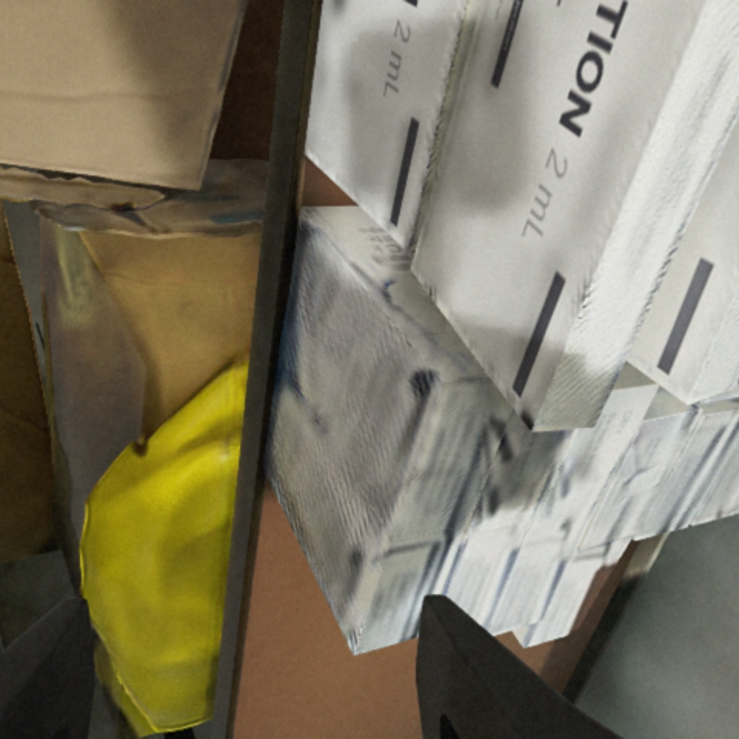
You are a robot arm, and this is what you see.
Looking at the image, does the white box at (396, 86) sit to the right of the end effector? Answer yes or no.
Yes.
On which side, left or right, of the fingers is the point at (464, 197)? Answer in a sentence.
Measured against the claw, the point at (464, 197) lies right.
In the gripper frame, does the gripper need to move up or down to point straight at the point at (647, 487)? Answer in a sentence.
In the end effector's frame, the vertical direction toward the point at (647, 487) is down.
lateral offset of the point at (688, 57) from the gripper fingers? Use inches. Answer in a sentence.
With respect to the gripper tips, the lateral displacement of the point at (688, 57) is 3.1 inches right.
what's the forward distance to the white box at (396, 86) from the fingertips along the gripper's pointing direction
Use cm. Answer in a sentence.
Measured along the approach axis, the fingertips are short of the white box at (396, 86) by 17.0 centimeters.
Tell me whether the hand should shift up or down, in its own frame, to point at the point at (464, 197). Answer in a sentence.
To aim directly at the point at (464, 197), the end effector must shift, in its own frame, up.
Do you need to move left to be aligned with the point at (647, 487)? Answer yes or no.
No.
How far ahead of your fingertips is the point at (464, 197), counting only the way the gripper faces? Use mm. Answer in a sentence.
Only counting the approach direction, the point at (464, 197) is forward of the fingertip plane by 137 millimeters.
